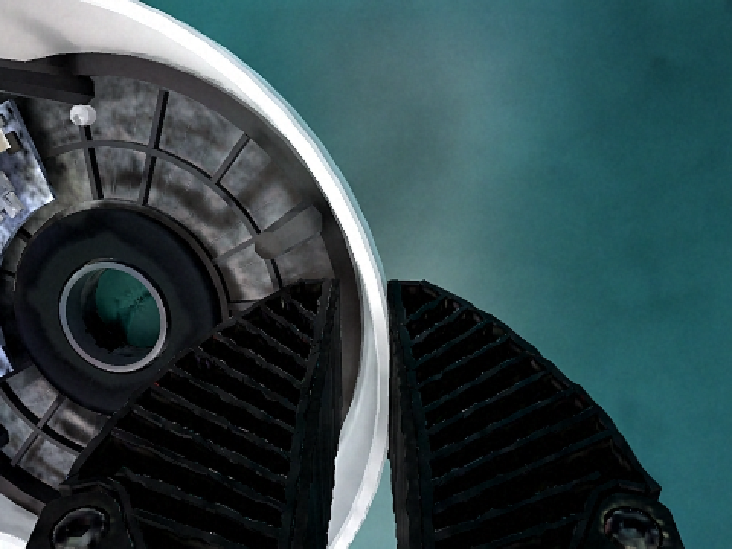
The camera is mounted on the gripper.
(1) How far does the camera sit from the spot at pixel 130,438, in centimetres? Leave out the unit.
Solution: 7.7
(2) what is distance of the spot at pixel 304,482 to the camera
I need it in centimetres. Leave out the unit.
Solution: 7.2
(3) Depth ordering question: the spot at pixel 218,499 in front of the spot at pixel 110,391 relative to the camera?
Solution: yep
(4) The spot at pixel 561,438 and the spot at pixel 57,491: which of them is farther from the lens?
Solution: spot at pixel 57,491
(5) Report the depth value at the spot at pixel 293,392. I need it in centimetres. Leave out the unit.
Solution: 8.5
